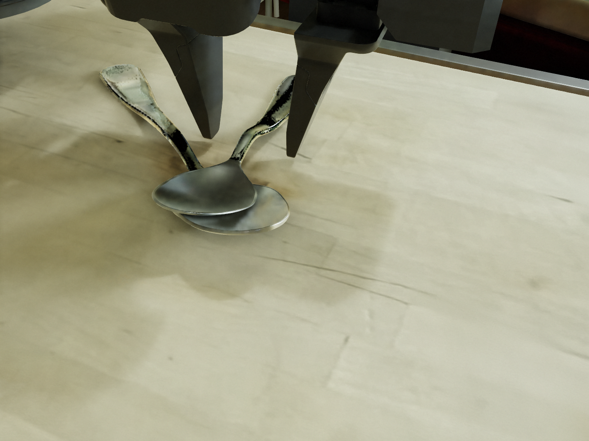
From this vantage point, how far off is the silver spoon at pixel (216, 188)?
Answer: 10.4 inches
Range to point (258, 426)?
Answer: 7.2 inches
Looking at this photo, is point (52, 362) farther from the camera than point (138, 279)?
Answer: No
Say whether point (409, 172) sits closer to the lens than point (586, 324) does.
Answer: No
